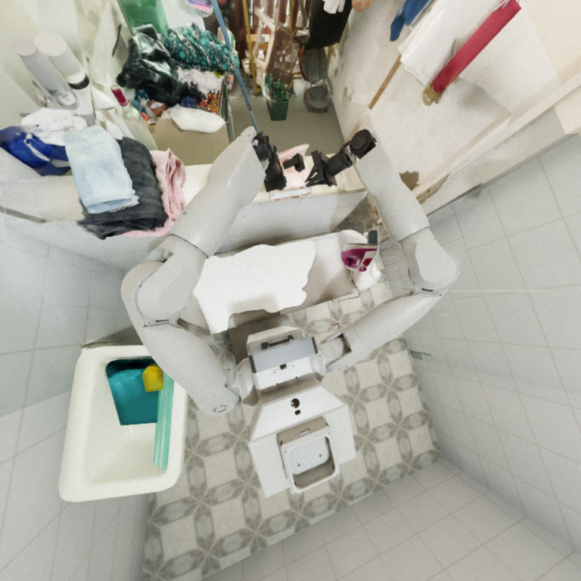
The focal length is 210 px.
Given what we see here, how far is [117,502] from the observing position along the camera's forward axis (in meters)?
1.210

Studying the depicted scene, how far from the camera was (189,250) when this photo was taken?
1.415ft

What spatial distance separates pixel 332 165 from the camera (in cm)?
68.6

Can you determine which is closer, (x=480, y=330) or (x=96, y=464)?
(x=96, y=464)

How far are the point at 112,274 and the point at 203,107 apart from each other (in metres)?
1.111

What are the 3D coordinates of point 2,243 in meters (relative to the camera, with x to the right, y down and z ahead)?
(-0.862, -0.142, 0.624)

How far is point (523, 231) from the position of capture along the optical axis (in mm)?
1123

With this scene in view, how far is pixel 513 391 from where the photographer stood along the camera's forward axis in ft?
4.420

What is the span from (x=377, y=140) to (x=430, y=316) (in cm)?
170.6

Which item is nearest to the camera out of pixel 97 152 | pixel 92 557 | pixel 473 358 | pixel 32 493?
pixel 97 152

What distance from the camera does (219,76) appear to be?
120.1cm

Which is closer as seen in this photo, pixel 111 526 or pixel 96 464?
pixel 96 464

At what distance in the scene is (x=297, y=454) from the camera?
0.526 meters

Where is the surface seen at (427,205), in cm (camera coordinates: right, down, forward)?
(100.5, -62.3, 152.5)

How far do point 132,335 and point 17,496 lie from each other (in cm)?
75.7

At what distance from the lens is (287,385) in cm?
62.4

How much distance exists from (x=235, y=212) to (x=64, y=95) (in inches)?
26.99
